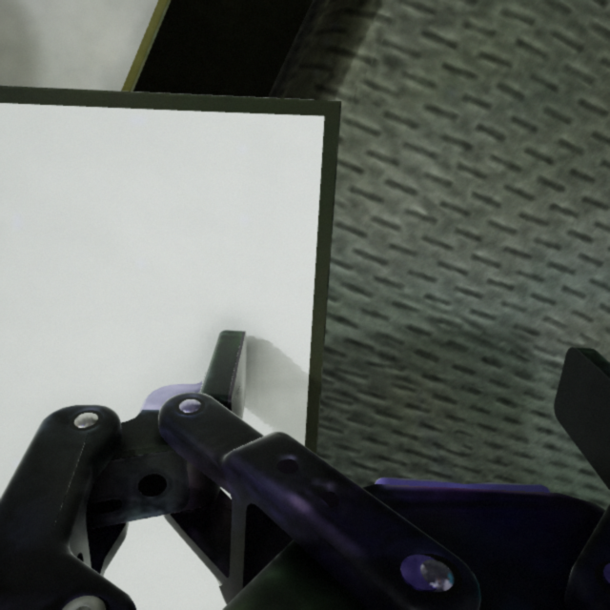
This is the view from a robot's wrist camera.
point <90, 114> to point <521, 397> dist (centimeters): 28.3
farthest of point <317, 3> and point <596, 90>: point <317, 3>
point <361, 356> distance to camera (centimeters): 30.7
